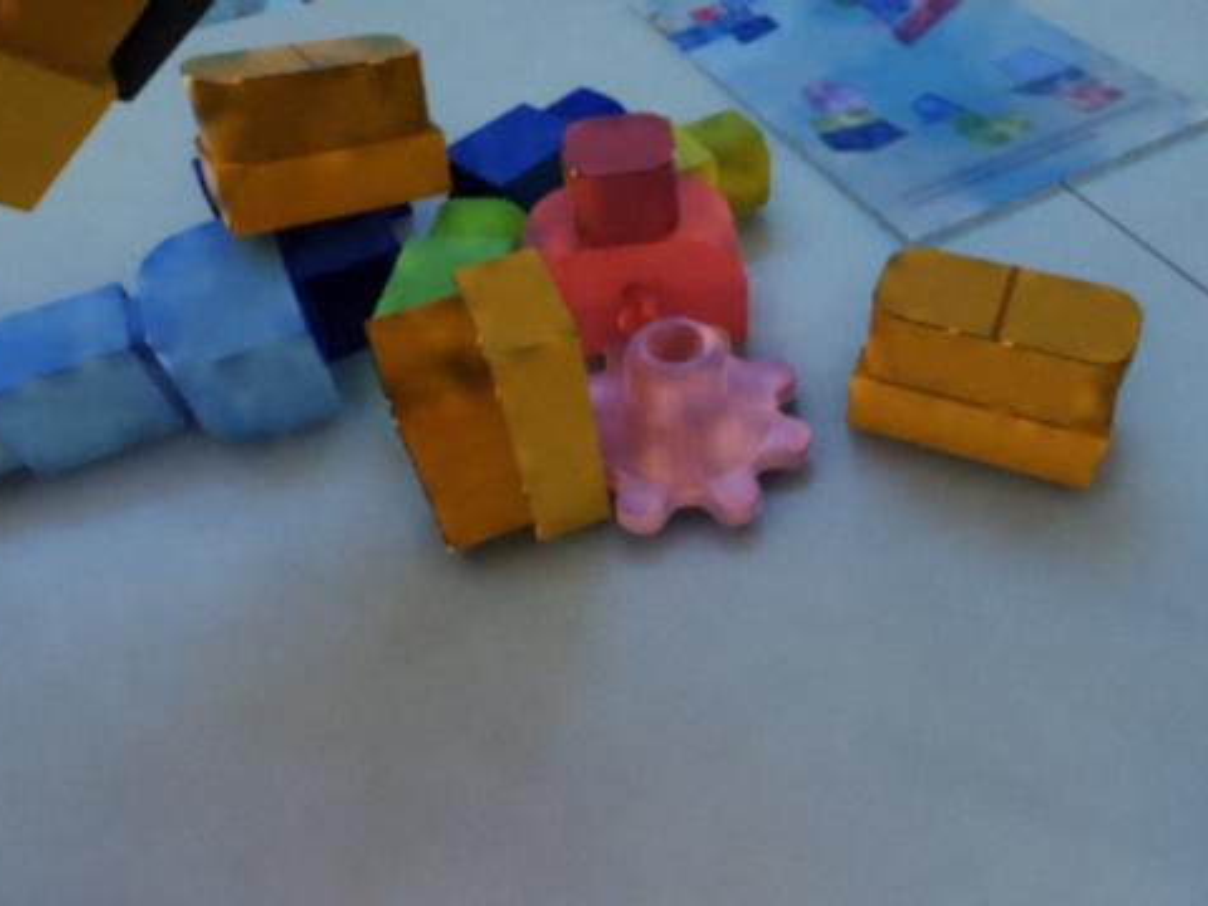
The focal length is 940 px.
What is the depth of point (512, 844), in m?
0.184
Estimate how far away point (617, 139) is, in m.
0.238
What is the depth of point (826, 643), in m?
0.209
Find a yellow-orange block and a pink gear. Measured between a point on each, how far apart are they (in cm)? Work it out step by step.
Yellow-orange block: pixel (338, 117), depth ~ 25.2 cm
Pink gear: pixel (675, 434), depth ~ 22.9 cm
Offset in the image plane ~ 12.5 cm
Depth offset = 25.2 - 22.9 = 2.3 cm
Distance = sqrt(offset in the image plane**2 + depth offset**2) = sqrt(12.5**2 + 2.3**2) = 12.7 cm
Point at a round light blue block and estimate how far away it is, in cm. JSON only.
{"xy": [205, 290], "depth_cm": 25.0}
